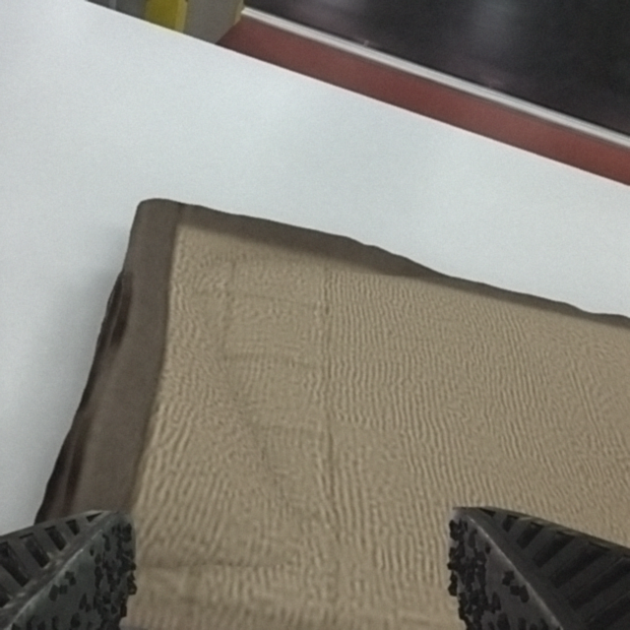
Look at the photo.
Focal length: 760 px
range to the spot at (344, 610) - 18.5 cm
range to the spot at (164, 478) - 18.6 cm
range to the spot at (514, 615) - 7.4 cm
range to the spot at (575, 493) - 23.4 cm
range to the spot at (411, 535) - 20.6 cm
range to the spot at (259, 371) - 24.3 cm
